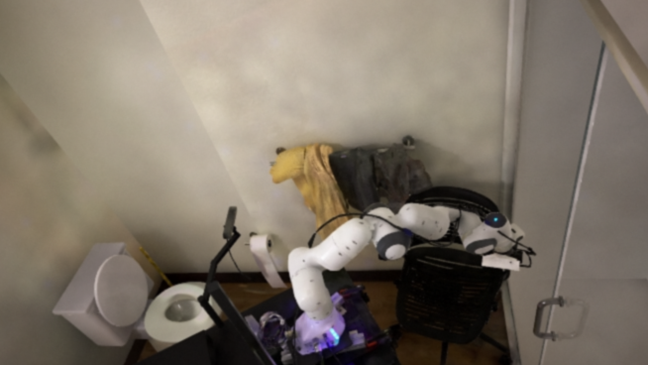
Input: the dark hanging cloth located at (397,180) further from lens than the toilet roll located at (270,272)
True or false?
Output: False.
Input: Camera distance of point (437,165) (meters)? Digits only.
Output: 2.10
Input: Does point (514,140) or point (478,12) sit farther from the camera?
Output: point (514,140)
